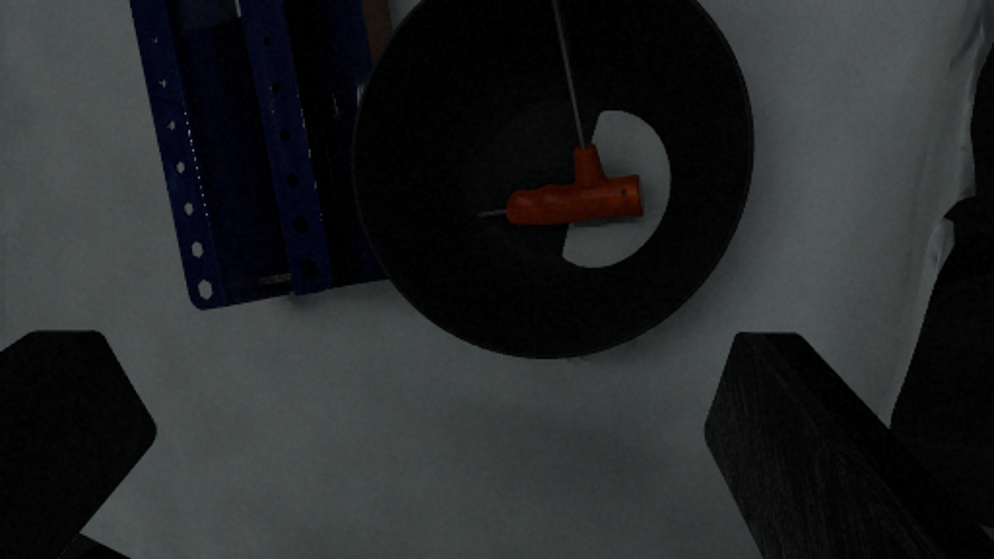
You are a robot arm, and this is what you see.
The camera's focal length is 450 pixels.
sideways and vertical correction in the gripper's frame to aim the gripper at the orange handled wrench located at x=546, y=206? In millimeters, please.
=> 36 millimeters to the right, then 43 millimeters down
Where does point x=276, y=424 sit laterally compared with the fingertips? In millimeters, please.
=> 155 millimeters to the left
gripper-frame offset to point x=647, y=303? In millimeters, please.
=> 79 millimeters to the right, then 69 millimeters down, then 108 millimeters forward
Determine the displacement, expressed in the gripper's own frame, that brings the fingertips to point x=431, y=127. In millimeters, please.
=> 25 millimeters to the left, then 10 millimeters down, then 193 millimeters forward
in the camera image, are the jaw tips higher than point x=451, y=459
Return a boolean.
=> true
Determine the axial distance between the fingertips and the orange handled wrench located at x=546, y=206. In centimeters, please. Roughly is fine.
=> about 16 centimeters
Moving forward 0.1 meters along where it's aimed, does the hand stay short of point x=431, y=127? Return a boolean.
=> true
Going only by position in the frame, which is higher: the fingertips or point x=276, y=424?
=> the fingertips
